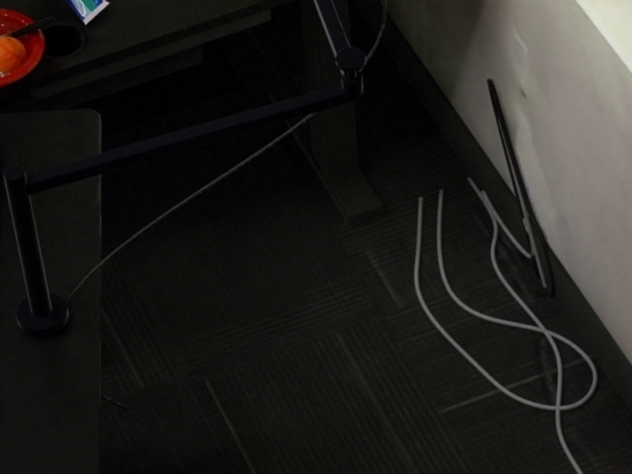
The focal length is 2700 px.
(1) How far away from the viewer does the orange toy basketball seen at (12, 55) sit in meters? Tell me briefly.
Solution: It's roughly 4.21 m from the lens.
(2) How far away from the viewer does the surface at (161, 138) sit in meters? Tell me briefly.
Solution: It's roughly 3.51 m from the lens.
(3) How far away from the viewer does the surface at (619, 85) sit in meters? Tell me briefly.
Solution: It's roughly 4.24 m from the lens.
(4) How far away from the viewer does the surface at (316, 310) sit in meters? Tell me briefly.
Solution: It's roughly 4.87 m from the lens.
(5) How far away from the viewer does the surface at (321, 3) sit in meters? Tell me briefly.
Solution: It's roughly 3.62 m from the lens.
